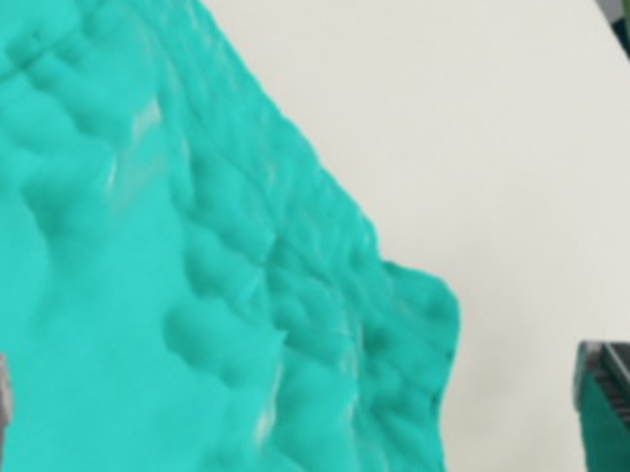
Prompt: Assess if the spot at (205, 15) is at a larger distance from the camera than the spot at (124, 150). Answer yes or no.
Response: yes

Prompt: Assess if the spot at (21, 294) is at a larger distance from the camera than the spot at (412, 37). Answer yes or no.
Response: no

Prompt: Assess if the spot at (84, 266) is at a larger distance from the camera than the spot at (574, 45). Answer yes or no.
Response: no

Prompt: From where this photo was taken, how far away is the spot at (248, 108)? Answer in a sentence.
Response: The estimated depth of the spot at (248, 108) from the camera is 360 millimetres.

